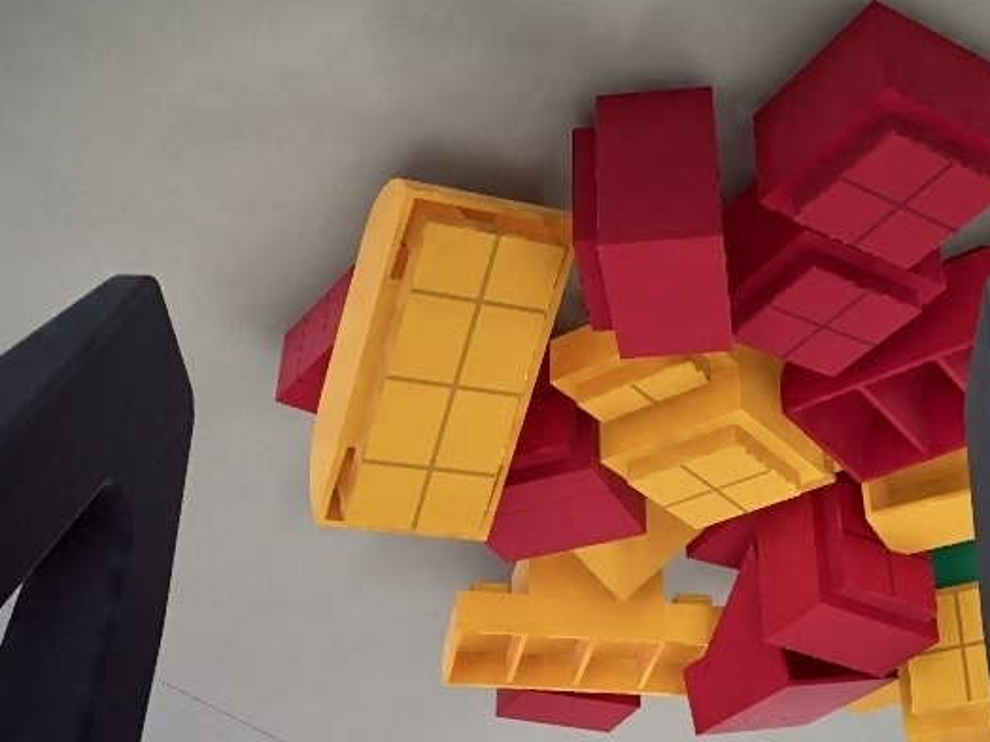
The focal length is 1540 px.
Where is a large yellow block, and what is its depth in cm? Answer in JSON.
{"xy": [465, 359], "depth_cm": 26.2}
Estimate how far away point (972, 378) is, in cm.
11.4
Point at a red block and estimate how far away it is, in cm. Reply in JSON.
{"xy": [620, 238], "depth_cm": 23.5}
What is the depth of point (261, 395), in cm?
32.4
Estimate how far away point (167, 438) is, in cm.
11.1
